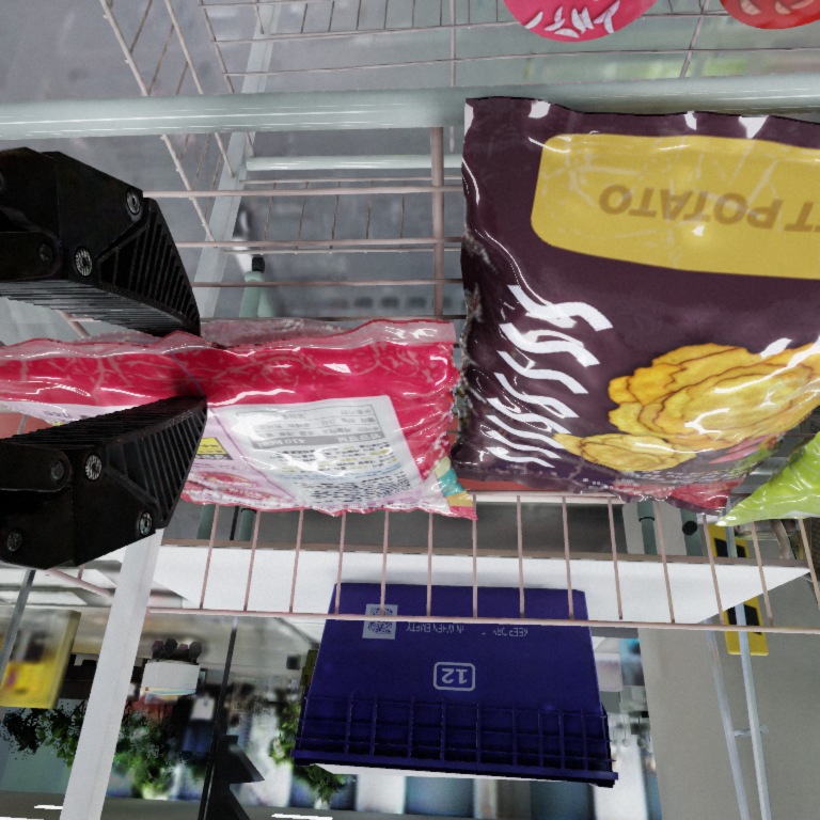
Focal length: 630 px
Determine the axial distance between the fingertips and the dark brown snack bag at pixel x=648, y=341. Tell me briefly.
Still 1.7 cm.
If the gripper moves 6 cm in the direction it points, is it still short of the green snack bag at pixel x=794, y=500, or not? Yes or no?
yes
What's the left-right separation from the fingertips to the dark brown snack bag at pixel x=648, y=341? Tell me briefly.
14.5 cm right, approximately.
The green snack bag at pixel x=794, y=500: left or right of the hand? Tell me briefly.
Right!
